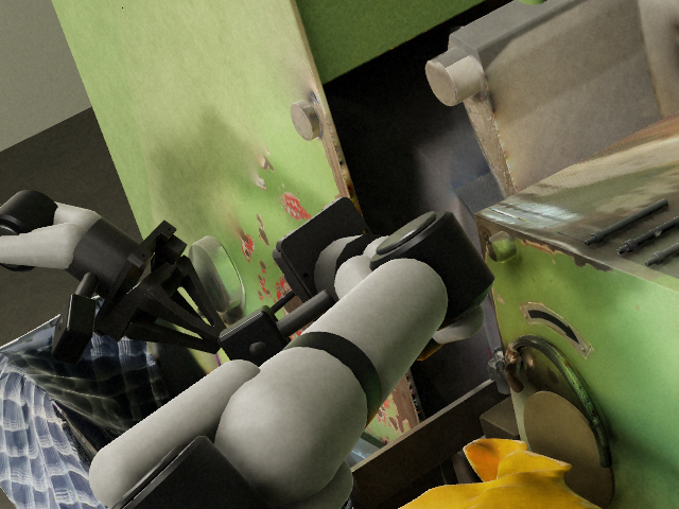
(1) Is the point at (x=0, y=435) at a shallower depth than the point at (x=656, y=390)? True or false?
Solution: false
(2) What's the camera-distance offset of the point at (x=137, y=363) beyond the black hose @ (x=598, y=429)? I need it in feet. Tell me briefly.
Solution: That's about 1.5 feet.
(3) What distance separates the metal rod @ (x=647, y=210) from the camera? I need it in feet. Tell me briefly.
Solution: The metal rod @ (x=647, y=210) sits about 3.8 feet away.
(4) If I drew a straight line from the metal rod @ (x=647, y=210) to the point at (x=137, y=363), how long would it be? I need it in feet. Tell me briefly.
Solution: The distance is about 2.2 feet.
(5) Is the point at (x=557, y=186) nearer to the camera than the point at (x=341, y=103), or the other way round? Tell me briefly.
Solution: The point at (x=557, y=186) is in front.
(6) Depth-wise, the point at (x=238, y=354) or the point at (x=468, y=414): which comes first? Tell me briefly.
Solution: Should be the point at (x=238, y=354).
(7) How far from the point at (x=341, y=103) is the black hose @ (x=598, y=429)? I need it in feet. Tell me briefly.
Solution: Roughly 1.5 feet in a straight line.
